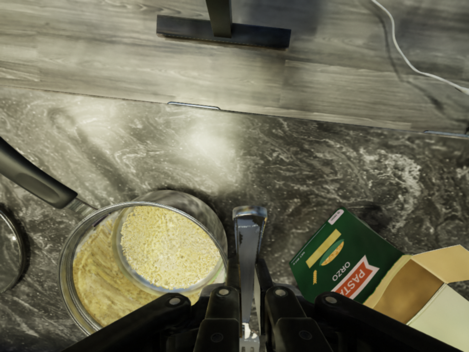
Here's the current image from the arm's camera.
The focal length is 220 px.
The lateral shift required before the jaws line up with the silver pot at pixel (82, 291) is 6.8 in to the left.
In the tool frame, the up-or-down offset from the tool line to the silver pot at pixel (82, 291) is 2.6 in down.
Along the camera's viewing axis, the silver pot at pixel (82, 291) is 9.3 in out.
